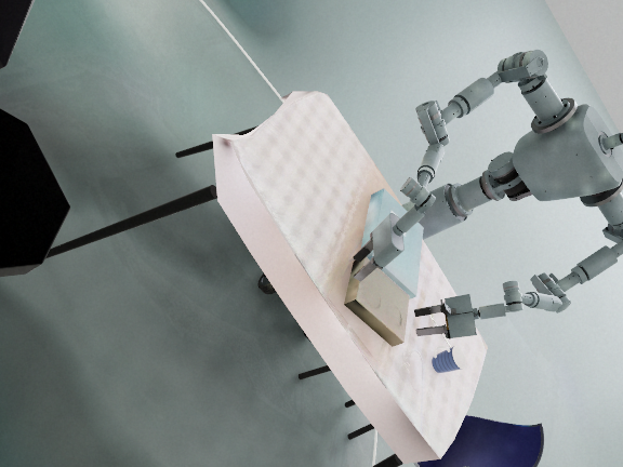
> camera to the blue mug near <453, 362> distance pls
2.49 meters
> Which of the spot at pixel <197, 171> and the spot at pixel <23, 54> is the camera farther from?
The spot at pixel <197, 171>
> depth of the spot at pixel <216, 238>
3.16 meters
> From the spot at pixel <197, 171>, how far is the blue mug near <453, 362>?
1.37 meters
> Which is the far one, the spot at pixel <156, 80> or the spot at pixel <132, 325>?
The spot at pixel <156, 80>
> distance from camera to the spot at pixel <220, 42>?
3.69 meters
> Report the depth value at the spot at pixel <193, 225>.
3.08 meters
